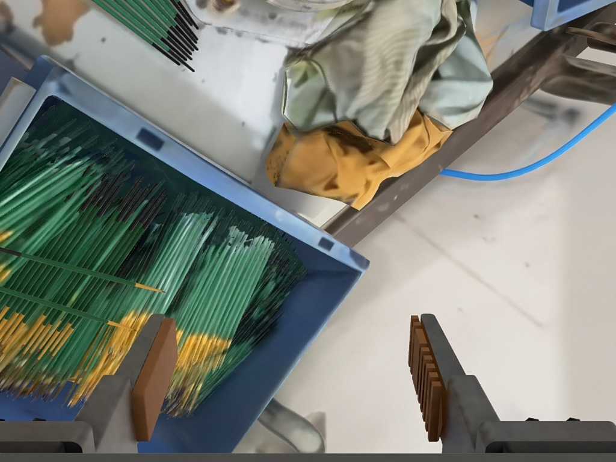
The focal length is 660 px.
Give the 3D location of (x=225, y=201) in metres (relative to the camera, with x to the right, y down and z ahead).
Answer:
(-0.076, -0.028, 0.611)

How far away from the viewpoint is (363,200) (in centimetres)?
73.0

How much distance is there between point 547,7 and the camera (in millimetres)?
685

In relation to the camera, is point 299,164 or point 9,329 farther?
point 299,164

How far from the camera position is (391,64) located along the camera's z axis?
26.40 inches

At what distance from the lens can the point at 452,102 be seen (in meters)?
0.733

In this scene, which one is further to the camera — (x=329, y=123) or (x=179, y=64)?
(x=329, y=123)

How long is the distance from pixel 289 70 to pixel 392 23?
0.113 meters

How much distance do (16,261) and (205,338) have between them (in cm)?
22.8

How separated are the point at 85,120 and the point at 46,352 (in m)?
0.216

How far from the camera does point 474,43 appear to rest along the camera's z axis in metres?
0.745

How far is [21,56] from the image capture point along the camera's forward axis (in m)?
0.487

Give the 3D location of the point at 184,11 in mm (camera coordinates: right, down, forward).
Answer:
(-107, -192, 576)

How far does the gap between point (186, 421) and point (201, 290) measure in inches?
8.51

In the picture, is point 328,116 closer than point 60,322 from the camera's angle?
No

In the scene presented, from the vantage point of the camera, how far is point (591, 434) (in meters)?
0.123

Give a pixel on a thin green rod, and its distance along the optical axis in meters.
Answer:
[59,307], 0.528 meters

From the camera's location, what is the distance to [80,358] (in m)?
0.605
